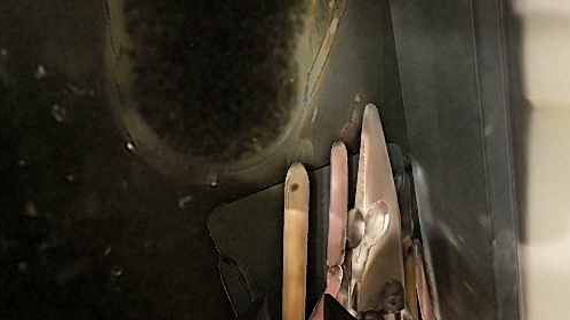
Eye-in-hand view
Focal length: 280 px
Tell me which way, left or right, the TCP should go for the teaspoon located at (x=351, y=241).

Right.

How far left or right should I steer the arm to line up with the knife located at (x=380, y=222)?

7.0 cm to the right.

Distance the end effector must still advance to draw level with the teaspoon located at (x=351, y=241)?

8.6 cm.

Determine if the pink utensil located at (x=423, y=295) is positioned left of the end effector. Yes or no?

No.

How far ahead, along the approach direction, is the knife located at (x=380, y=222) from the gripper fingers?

8.6 cm.

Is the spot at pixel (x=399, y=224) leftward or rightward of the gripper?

Right.

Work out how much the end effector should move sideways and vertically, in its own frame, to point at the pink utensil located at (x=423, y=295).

12.3 cm to the right / 7.9 cm down.

